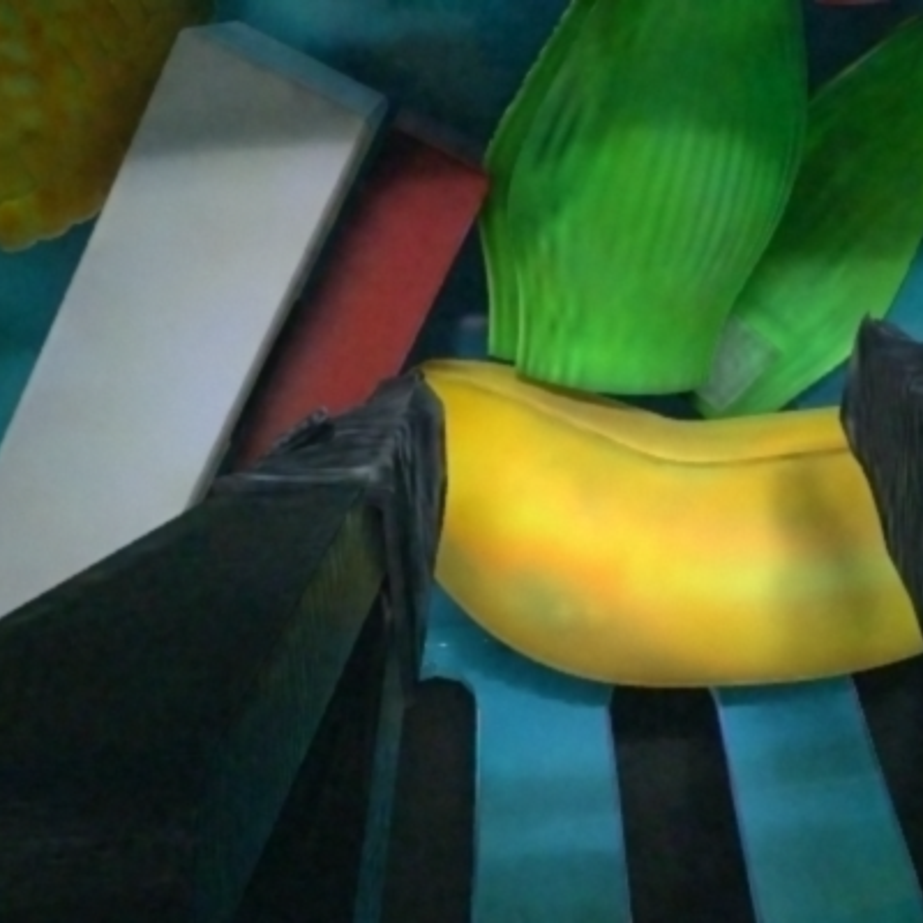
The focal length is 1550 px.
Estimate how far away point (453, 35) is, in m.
0.19
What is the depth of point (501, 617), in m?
0.18
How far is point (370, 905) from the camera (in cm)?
11.7
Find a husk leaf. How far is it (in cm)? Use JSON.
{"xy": [621, 139], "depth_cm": 16.4}
